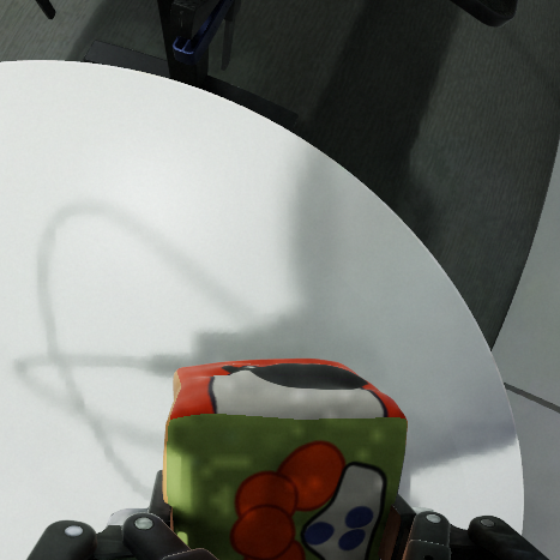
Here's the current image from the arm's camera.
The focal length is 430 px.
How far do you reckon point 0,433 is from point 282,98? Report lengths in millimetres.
966
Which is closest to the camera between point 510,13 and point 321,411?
point 321,411
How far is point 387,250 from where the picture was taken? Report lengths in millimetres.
261
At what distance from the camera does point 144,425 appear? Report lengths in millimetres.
237
